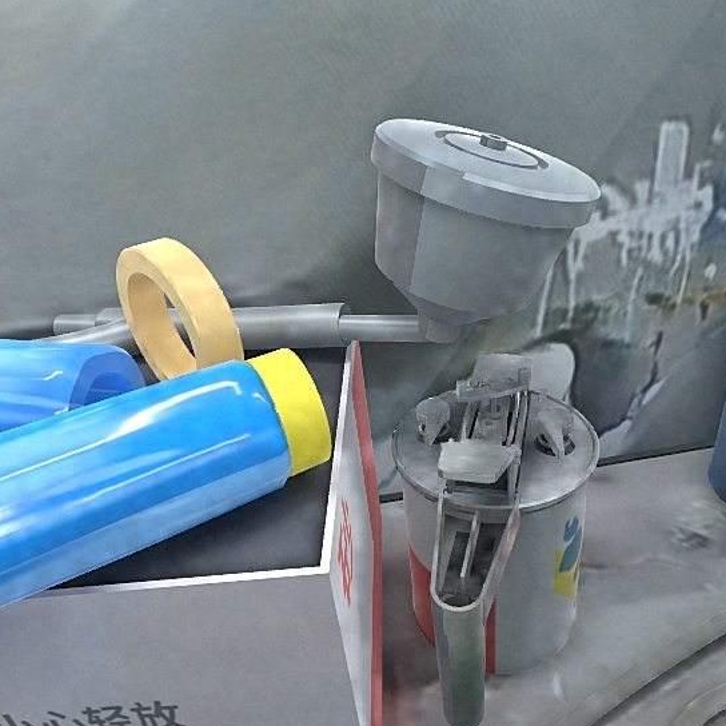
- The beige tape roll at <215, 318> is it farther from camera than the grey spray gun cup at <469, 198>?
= yes
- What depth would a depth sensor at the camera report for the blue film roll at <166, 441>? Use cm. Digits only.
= 19.0
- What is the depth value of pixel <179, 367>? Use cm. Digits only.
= 30.4
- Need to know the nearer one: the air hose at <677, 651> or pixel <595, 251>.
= air hose at <677, 651>
